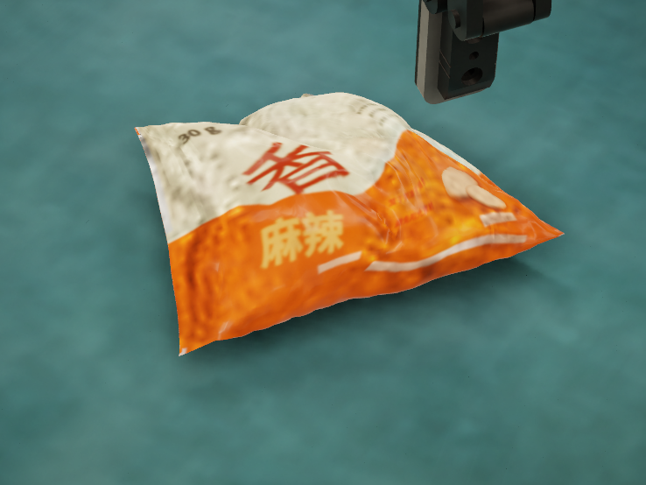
closer one (the surface at x=498, y=441, the surface at x=145, y=39): the surface at x=498, y=441
the surface at x=43, y=195 ↔ the surface at x=498, y=441 distance: 179mm
estimated 3D distance, the surface at x=398, y=321 to the surface at x=263, y=355: 46mm
the surface at x=398, y=321 z-depth: 683mm
the surface at x=145, y=39 to the surface at x=429, y=359 dist: 175mm
the surface at x=429, y=359 depth: 673mm
